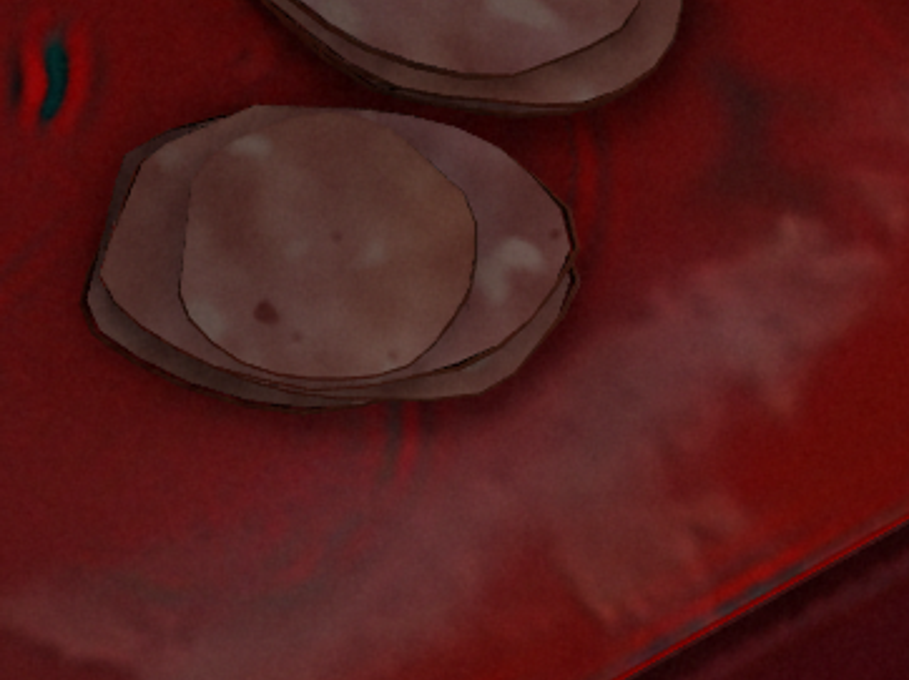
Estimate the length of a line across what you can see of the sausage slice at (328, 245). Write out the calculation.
True size ~ 6.1 cm
Edges: (125, 195), (549, 300)
Apparent size = sqrt((549 - 125)**2 + (300 - 195)**2) = 437 px
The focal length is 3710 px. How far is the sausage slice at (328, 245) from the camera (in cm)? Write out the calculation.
Depth = focal length * true size / apparent size = 3710 * 6.1 / 437 = 51.8 cm
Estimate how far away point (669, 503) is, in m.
0.522
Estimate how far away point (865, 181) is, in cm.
53.6
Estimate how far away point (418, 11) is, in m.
0.525
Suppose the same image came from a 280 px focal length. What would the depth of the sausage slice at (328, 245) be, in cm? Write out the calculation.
Depth = focal length * true size / apparent size = 280 * 6.1 / 437 = 3.9 cm
